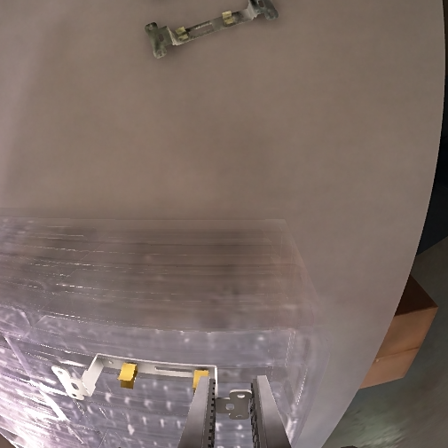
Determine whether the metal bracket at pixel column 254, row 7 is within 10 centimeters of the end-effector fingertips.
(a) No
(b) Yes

a

